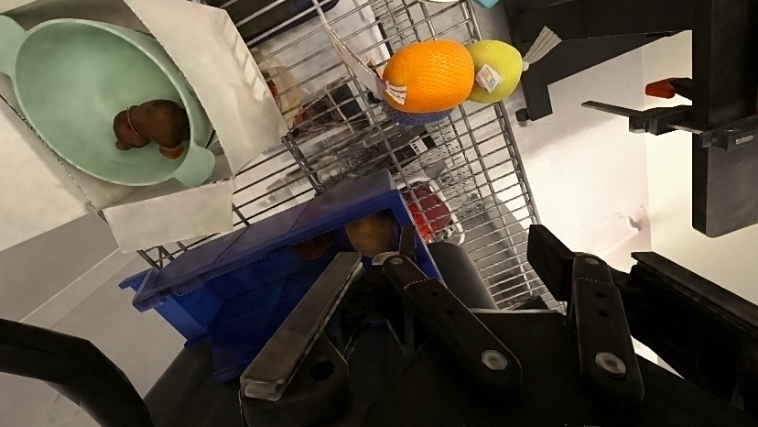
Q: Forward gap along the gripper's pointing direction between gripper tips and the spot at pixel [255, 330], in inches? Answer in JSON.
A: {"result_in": 5.7}
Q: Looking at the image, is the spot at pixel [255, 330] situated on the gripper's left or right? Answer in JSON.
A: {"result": "left"}
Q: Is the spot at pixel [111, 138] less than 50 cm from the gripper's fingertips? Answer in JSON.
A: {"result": true}
